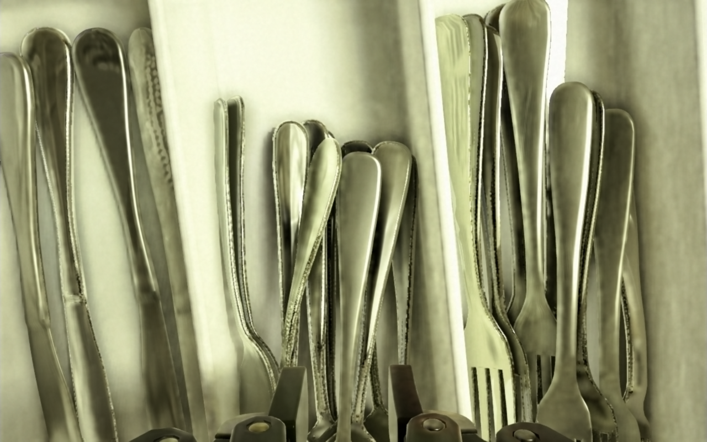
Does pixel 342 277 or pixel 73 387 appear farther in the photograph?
pixel 73 387

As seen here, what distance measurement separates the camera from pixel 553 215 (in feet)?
0.72

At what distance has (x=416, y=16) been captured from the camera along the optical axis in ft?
0.62

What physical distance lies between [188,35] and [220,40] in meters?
0.02

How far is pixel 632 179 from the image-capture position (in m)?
0.22

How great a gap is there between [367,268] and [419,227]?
33mm

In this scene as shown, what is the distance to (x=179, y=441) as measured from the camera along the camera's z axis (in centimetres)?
11.3

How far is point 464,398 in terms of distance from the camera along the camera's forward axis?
196mm

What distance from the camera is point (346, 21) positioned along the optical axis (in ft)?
0.74

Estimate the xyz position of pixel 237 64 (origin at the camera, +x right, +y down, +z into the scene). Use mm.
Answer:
(-49, -66, 228)

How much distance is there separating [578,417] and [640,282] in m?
0.06

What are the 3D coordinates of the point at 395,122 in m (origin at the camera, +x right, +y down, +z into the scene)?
(0.018, -0.042, 0.229)

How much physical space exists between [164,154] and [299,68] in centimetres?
6.7

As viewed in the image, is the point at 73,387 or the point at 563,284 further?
the point at 73,387

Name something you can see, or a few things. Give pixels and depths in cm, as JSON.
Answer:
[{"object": "spoon", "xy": [360, 206], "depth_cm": 21.2}, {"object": "utensil", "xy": [569, 131], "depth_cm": 21.7}, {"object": "knife", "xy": [48, 378], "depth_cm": 23.6}]

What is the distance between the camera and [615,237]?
0.716ft

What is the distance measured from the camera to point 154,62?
8.83 inches

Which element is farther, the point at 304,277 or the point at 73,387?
the point at 73,387
